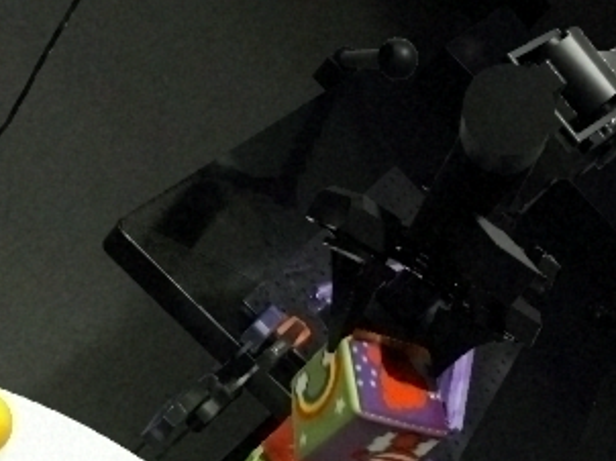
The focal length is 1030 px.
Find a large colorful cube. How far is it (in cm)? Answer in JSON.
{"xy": [378, 411], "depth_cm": 67.0}
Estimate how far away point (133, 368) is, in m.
2.102
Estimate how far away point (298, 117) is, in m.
1.407
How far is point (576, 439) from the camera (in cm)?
143.4
